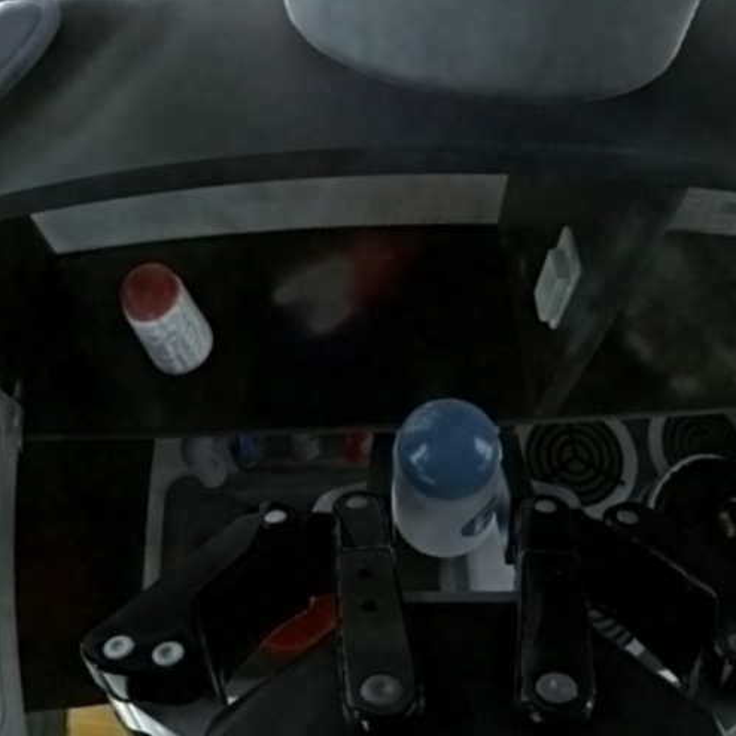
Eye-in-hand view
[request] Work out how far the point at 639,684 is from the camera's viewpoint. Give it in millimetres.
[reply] 73 mm
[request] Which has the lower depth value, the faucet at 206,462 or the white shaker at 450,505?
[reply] The white shaker
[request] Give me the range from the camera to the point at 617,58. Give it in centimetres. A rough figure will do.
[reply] 11 cm
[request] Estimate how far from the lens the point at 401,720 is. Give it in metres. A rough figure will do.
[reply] 0.07 m
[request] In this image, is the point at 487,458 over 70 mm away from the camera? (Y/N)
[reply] Y
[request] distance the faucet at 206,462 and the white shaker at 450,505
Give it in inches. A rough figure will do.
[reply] 9 in
